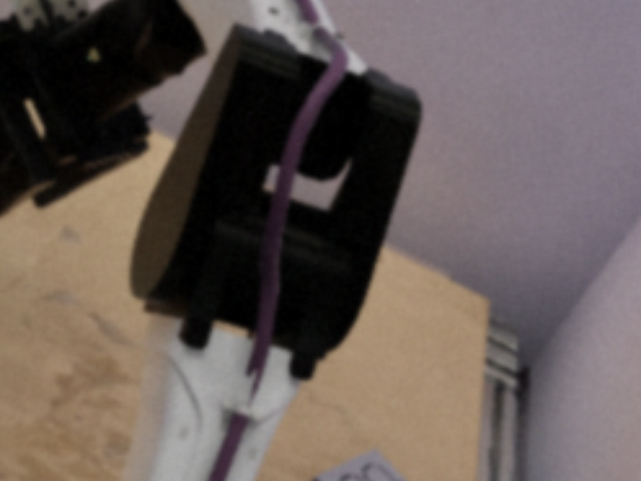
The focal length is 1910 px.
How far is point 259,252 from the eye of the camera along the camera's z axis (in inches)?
32.44

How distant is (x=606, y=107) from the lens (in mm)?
1481

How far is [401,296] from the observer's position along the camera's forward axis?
151.7cm

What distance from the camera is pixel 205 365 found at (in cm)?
82.0

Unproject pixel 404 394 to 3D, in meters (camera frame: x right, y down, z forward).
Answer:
(0.062, 0.114, 1.420)

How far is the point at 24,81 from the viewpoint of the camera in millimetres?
1121

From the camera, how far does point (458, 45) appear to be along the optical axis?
1467mm

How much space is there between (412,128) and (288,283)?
0.088 metres

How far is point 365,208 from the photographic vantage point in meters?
0.839

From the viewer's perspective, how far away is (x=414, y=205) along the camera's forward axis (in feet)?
5.085

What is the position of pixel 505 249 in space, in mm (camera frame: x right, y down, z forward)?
(152, 8, 1563)

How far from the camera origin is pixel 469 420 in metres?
1.434

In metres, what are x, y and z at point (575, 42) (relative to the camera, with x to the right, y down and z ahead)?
(0.196, -0.152, 1.454)
